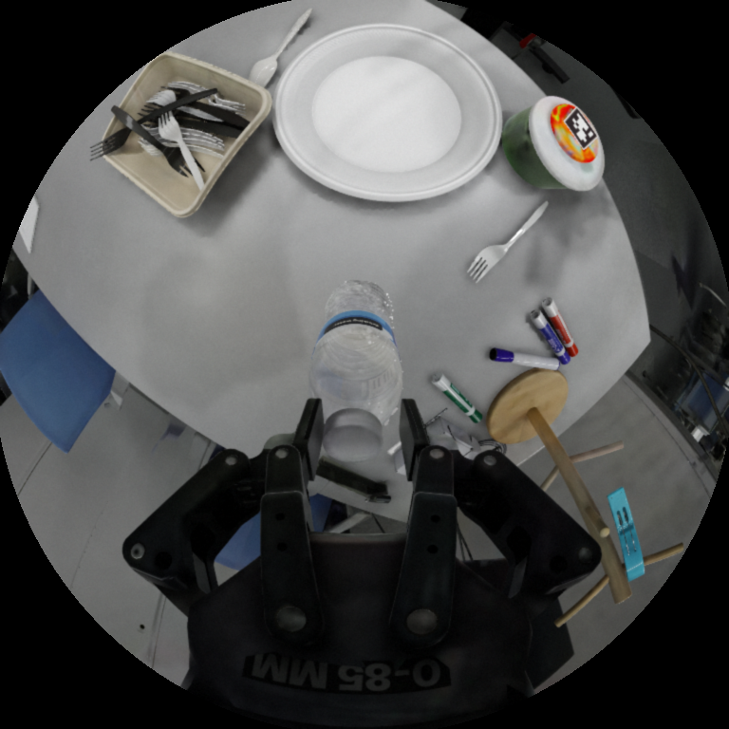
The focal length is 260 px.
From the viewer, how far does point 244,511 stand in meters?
0.080

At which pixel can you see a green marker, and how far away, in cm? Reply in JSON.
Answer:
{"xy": [439, 382], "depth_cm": 32.2}

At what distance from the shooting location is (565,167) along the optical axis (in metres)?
0.134

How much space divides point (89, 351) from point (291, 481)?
91.5 centimetres

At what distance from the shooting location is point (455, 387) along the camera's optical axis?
1.101 ft

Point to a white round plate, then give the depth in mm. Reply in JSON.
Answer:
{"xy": [332, 103], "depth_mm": 161}

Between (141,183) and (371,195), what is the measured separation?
251 millimetres

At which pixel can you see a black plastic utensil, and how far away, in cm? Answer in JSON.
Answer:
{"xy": [202, 125], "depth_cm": 14.8}

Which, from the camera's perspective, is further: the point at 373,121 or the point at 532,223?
the point at 532,223

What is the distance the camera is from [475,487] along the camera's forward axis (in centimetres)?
7.6

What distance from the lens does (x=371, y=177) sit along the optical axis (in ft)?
0.654

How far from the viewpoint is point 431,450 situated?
85mm

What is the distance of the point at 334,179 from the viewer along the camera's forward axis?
0.191 m

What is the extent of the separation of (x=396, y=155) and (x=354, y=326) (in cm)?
19.2

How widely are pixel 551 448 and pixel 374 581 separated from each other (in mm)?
372

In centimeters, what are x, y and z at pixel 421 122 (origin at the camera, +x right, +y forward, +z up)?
(5.8, 17.3, 24.5)

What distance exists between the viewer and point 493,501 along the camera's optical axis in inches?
3.29

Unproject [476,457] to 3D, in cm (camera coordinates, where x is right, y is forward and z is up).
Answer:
(4.0, 8.0, -3.3)

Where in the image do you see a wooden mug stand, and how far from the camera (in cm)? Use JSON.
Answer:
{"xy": [549, 396], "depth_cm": 34.7}

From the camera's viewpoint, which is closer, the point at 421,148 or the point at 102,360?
the point at 421,148

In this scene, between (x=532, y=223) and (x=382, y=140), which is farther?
(x=532, y=223)
